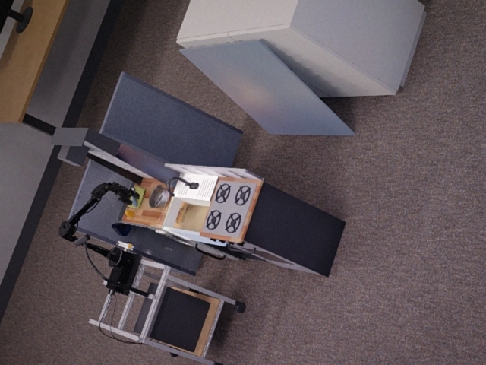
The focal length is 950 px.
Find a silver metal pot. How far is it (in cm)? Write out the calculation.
Location: (157, 199)
Edges: (154, 208), (163, 186)
Apparent size = √((163 − 154)² + (208 − 186)²) = 24 px
True size ≈ 11.1 cm
Depth = focal length × true size ÷ apparent size = 950 × 11.1 ÷ 24 = 439.4 cm
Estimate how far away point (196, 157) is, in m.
5.06
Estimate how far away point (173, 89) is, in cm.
601.4
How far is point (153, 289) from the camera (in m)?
4.48
